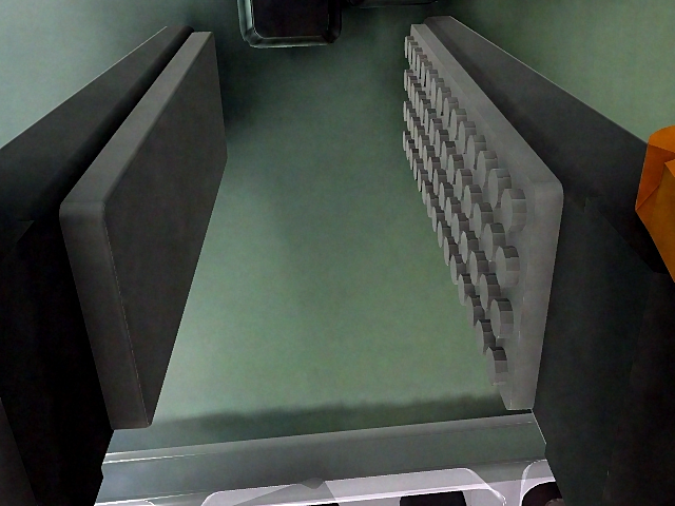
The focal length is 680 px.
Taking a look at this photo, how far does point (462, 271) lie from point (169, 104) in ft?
0.112

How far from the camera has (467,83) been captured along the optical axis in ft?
0.230

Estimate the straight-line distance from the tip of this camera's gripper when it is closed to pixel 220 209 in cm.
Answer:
2.9

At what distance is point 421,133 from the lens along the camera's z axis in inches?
3.63

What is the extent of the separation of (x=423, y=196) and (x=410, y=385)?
2.54 inches

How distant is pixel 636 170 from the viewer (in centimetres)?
4.6

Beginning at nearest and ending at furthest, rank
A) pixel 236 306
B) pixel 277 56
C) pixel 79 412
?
pixel 79 412, pixel 277 56, pixel 236 306

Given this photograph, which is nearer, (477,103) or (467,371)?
(477,103)

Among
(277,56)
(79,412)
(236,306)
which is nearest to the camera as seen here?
(79,412)

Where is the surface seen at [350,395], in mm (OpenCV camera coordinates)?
(3, 30, 144)

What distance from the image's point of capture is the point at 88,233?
4.6 cm

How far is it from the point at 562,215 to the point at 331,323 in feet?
0.298

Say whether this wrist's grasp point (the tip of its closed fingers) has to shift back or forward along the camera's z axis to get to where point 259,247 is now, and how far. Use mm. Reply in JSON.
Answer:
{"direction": "forward", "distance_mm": 21}

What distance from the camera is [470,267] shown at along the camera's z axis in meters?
0.063

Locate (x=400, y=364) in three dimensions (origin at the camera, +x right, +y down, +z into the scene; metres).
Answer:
(0.013, 0.023, 0.140)

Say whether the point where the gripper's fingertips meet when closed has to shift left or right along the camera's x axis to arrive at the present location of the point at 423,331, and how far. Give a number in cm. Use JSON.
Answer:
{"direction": "right", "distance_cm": 2.1}

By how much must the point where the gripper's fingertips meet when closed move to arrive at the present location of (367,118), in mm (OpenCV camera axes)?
(9, 1, 11)

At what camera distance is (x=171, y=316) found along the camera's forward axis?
0.064m

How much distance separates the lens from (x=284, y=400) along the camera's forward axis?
0.470 ft

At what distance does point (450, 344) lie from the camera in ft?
0.454

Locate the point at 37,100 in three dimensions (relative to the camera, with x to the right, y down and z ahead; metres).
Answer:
(-0.049, -0.025, 0.111)

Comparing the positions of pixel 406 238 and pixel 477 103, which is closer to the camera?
pixel 477 103

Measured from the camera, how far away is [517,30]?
0.109 meters

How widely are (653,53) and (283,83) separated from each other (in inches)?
2.42

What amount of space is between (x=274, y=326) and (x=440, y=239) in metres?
0.063

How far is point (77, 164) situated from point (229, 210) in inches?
2.80
